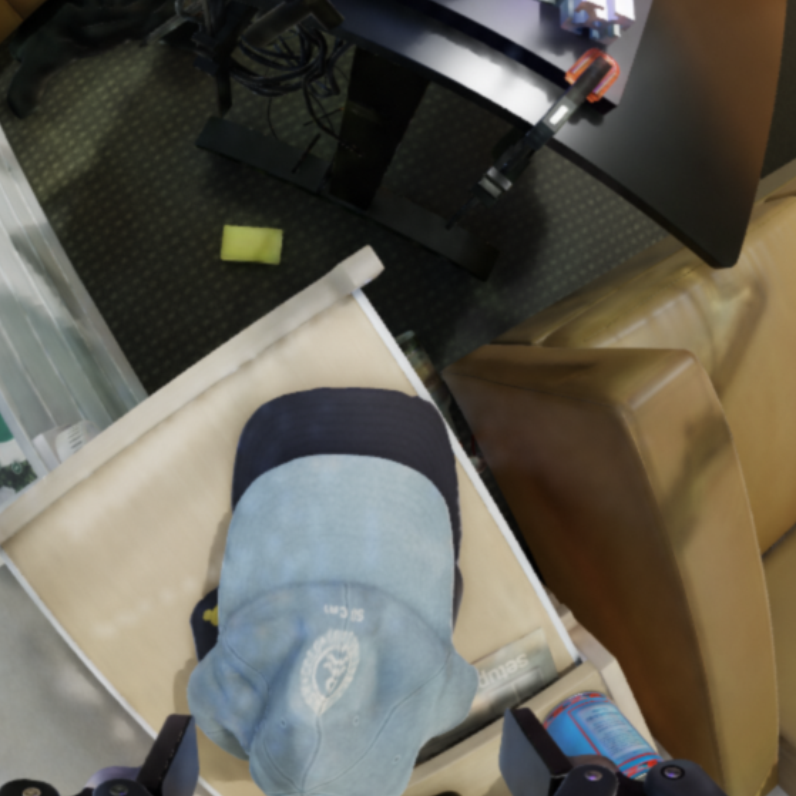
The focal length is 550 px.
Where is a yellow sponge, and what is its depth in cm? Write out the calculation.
Location: (252, 247)
Opposite edges: (222, 242), (281, 247)
Apparent size = √((281 − 222)² + (247 − 242)²) = 59 px
Physical size ≈ 11.5 cm
Distance from the camera = focal length × physical size / apparent size = 550 × 11.5 / 59 = 107.2 cm
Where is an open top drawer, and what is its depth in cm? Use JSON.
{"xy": [143, 491], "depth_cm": 39.1}
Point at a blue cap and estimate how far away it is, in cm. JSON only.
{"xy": [351, 583], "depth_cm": 33.1}
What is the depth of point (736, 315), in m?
0.621
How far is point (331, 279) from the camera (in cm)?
36.8
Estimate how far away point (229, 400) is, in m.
0.384
